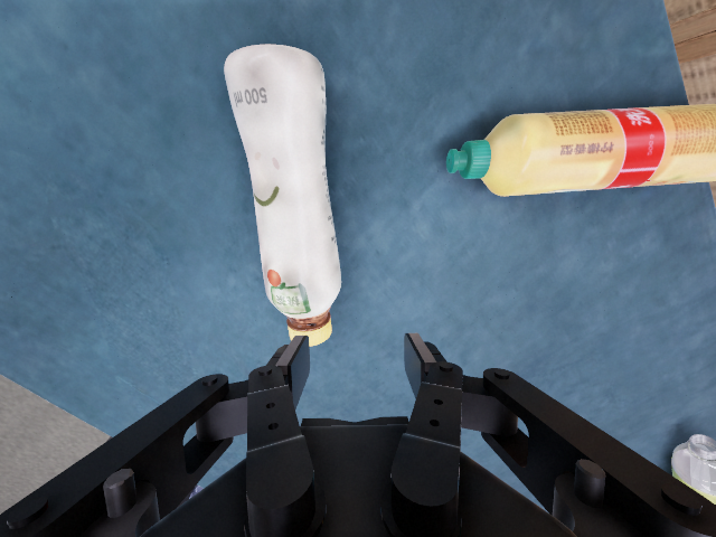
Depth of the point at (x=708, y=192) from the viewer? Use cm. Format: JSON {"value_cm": 26.4}
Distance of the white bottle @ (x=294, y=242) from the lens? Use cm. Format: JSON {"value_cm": 19.9}
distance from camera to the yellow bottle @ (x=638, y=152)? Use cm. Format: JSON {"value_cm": 19.1}
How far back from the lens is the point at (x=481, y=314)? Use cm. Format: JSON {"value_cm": 30.7}
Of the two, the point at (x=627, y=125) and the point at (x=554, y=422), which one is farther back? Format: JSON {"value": "point at (x=627, y=125)"}
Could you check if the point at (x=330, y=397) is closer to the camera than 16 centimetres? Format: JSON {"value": false}
